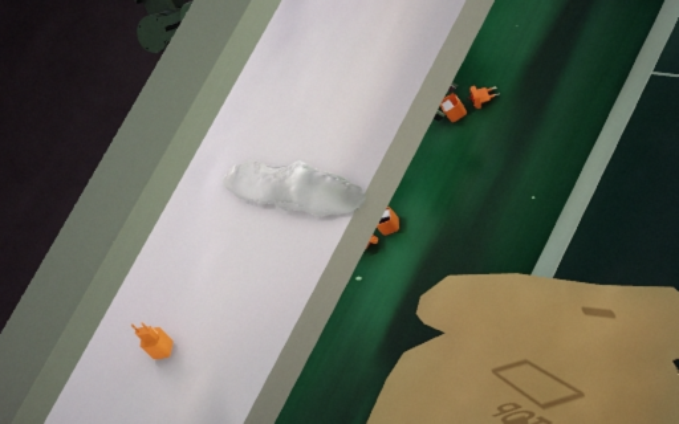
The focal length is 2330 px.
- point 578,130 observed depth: 4.0 m
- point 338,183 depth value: 3.5 m
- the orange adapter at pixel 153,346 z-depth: 3.4 m
